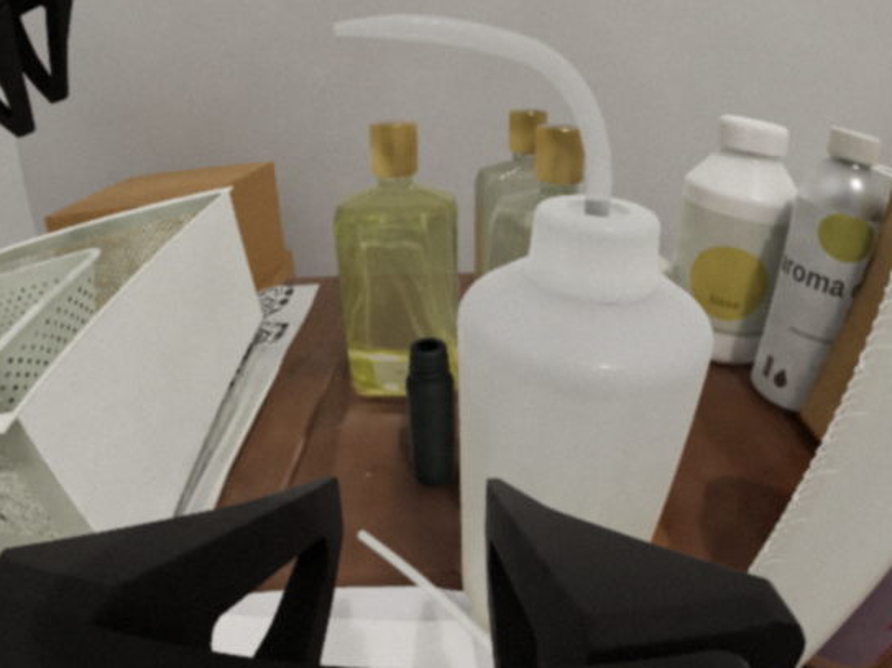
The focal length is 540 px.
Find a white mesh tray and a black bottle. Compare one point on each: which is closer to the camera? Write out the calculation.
White mesh tray: pixel (128, 462), depth ≈ 21.8 cm
Black bottle: pixel (437, 407), depth ≈ 25.3 cm
Comparison: 21.8 < 25.3
Answer: white mesh tray
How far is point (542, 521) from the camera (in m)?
0.069
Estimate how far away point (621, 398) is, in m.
0.121
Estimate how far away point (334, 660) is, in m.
0.188
